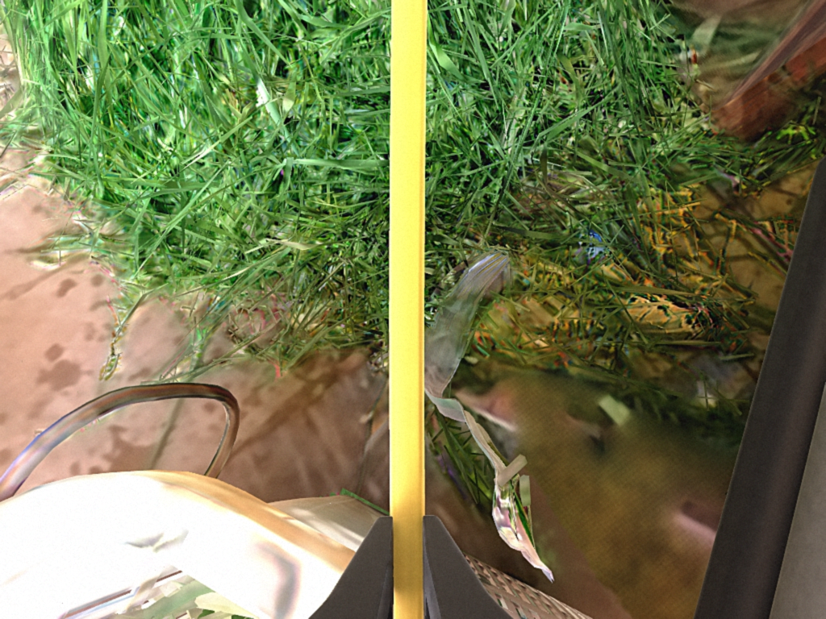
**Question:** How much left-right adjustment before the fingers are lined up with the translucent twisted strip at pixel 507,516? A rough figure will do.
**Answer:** It's 0.04 metres right.

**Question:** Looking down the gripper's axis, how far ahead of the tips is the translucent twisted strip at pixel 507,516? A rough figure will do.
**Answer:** 0.07 metres along the approach axis.

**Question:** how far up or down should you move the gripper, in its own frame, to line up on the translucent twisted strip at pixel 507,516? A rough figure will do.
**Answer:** Shift 0.06 metres down.

